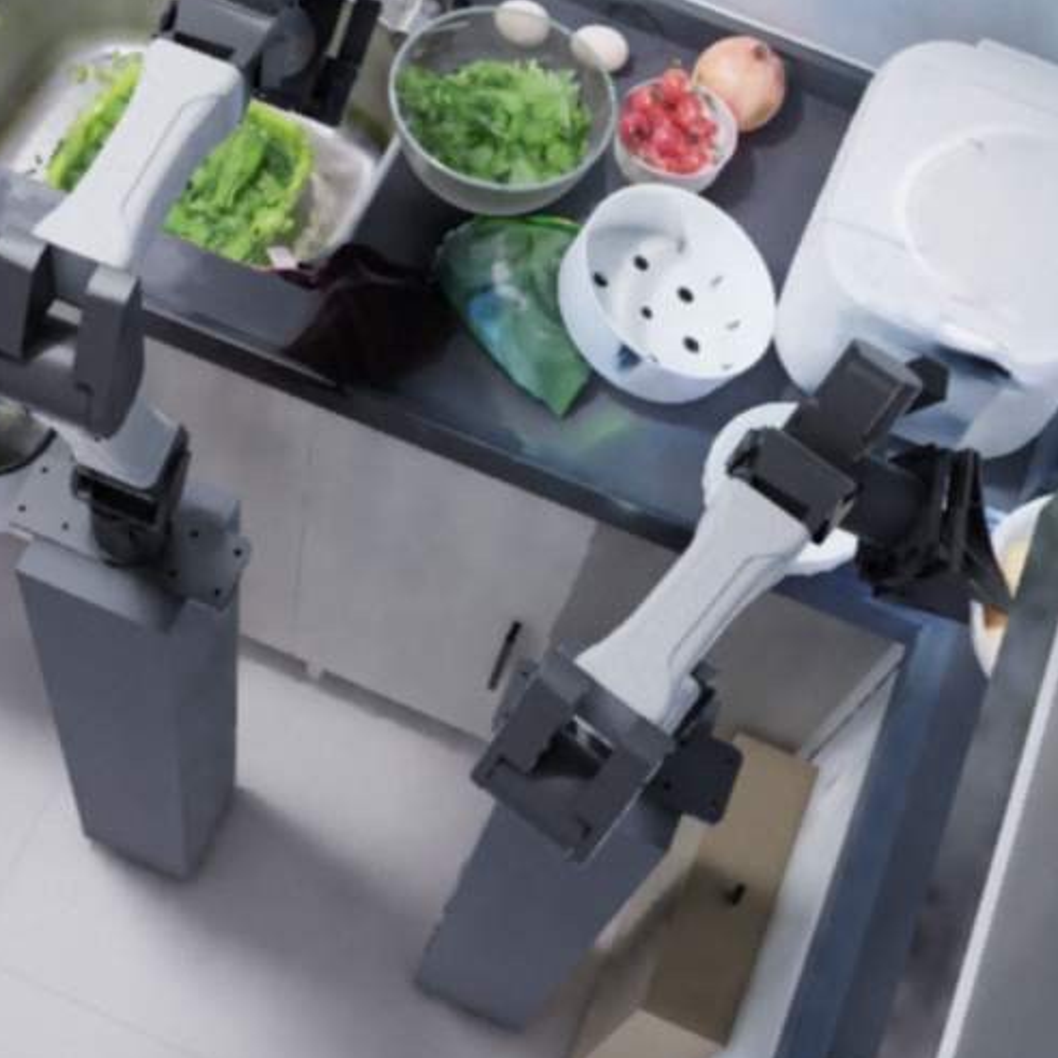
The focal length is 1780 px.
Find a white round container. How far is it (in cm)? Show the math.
Pixel: (746, 317)
Endpoints: (588, 218), (741, 372)
Span in pixels = sqrt((741 - 588)^2 + (372 - 218)^2) = 217 px
Real span ≈ 19.3 cm
Depth = focal length * real span / span in pixels = 1780 * 19.3 / 217 = 158.3 cm
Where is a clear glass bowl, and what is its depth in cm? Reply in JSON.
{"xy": [444, 50], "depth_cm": 166.1}
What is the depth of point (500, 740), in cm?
109.2
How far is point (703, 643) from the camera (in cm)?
109.0
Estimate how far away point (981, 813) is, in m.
0.63
